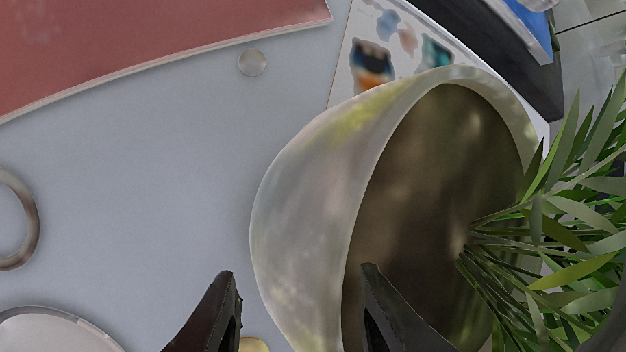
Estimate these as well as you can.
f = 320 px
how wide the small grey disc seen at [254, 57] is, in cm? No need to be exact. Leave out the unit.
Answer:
2
